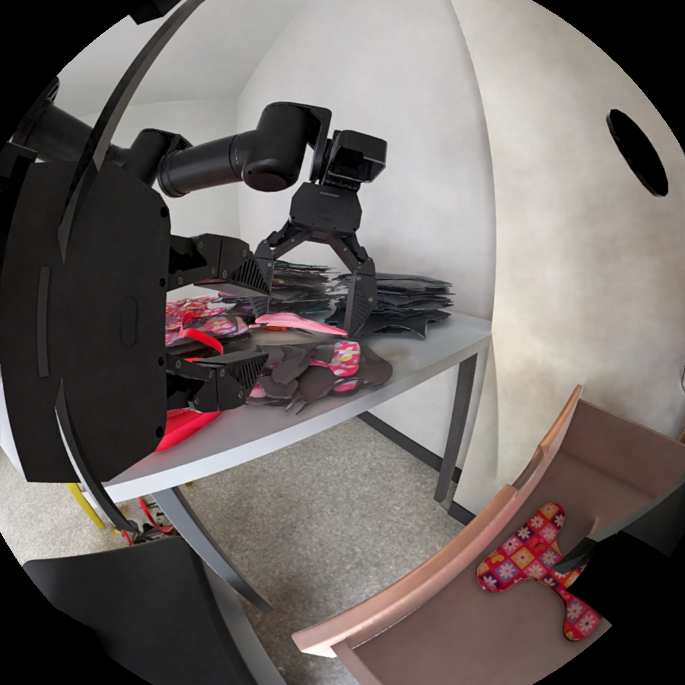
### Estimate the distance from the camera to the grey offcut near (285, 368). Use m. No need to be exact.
0.42 m

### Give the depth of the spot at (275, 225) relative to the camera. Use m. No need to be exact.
1.66 m

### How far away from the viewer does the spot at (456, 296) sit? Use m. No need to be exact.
0.75 m

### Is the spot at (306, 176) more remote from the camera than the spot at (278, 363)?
Yes

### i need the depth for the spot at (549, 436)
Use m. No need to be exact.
0.25 m

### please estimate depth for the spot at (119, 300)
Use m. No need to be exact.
0.05 m

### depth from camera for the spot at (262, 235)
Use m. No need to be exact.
1.90 m

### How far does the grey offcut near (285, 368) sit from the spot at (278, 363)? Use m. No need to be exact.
0.04 m

